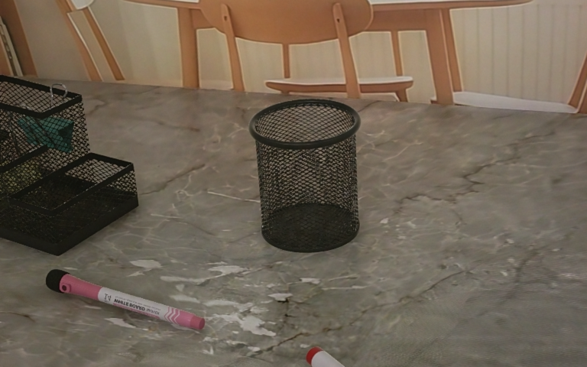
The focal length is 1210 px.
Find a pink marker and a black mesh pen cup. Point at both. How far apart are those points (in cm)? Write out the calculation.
Pink marker: at (121, 300), depth ≈ 89.1 cm
Black mesh pen cup: at (334, 219), depth ≈ 95.6 cm
Difference across the image ≈ 17.0 cm
Depth difference = 95.6 − 89.1 = 6.5 cm
Straight-line distance = √(difference across the image² + depth difference²) = √(17.0² + 6.5²) = 18.2 cm
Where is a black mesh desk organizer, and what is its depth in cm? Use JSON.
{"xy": [69, 202], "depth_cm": 97.4}
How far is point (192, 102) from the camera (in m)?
1.26
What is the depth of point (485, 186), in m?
1.05
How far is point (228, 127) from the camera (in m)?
1.20
